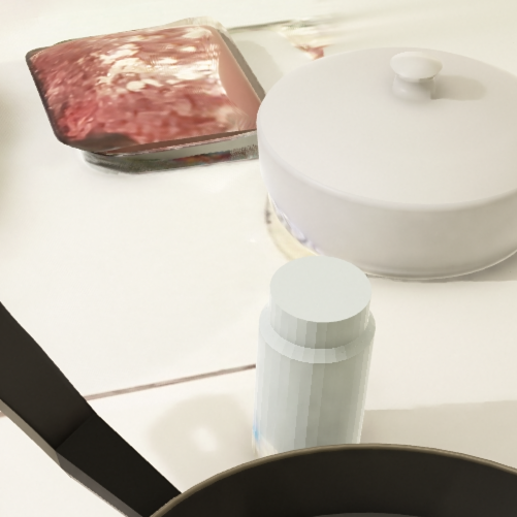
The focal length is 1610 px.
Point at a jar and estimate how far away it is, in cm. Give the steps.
Location: (311, 392)
Edges: (254, 380), (367, 388)
Apparent size = √((367 − 254)² + (388 − 380)²) = 113 px
Real size ≈ 4.8 cm
Distance from the camera = focal length × real size ÷ apparent size = 1610 × 4.8 ÷ 113 = 68.4 cm
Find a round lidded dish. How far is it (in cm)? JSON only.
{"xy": [452, 246], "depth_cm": 82.2}
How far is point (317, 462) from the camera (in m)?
0.643
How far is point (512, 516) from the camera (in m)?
0.639
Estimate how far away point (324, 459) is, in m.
0.643
